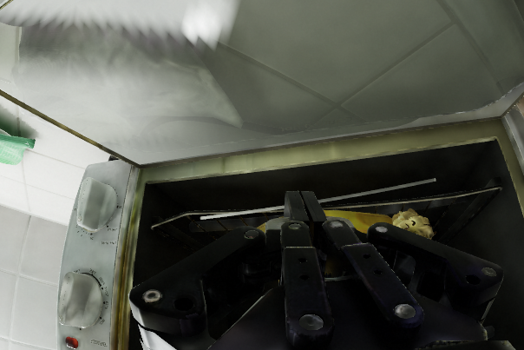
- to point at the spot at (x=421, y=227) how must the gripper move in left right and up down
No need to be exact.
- Right: 8 cm; down: 2 cm.
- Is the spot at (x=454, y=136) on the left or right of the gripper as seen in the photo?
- Right.
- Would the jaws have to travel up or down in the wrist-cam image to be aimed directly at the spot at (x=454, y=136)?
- Up.
